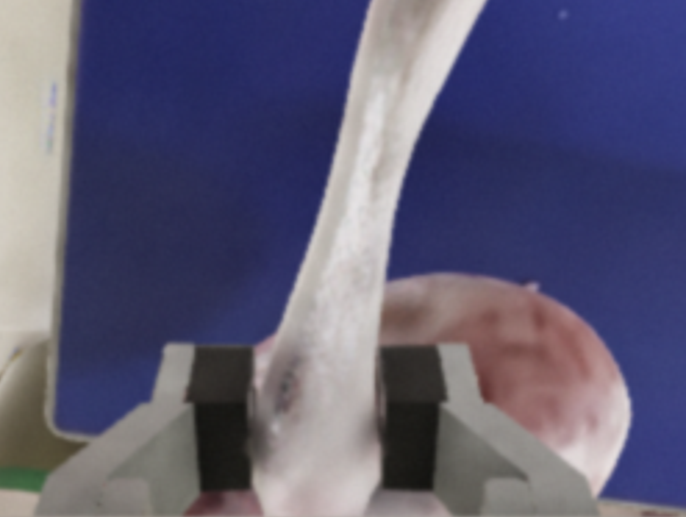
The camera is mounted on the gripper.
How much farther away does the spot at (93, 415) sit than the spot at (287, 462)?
5.6 inches

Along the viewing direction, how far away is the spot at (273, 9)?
9.1 inches

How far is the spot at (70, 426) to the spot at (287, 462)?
6.5 inches

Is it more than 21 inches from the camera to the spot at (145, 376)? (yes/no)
no

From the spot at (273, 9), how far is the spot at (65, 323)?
4.4 inches

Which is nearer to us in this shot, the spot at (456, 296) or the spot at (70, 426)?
the spot at (456, 296)

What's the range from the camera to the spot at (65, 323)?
10.7 inches

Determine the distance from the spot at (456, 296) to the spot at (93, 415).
5.8 inches

